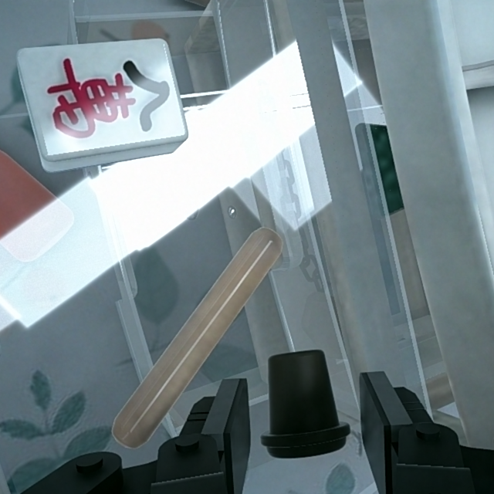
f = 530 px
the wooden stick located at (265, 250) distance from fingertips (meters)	0.06
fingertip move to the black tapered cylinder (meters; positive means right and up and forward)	0.00, -0.01, 0.02
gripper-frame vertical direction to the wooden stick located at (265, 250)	up
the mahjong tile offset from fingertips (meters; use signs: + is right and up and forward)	-0.07, 0.09, 0.01
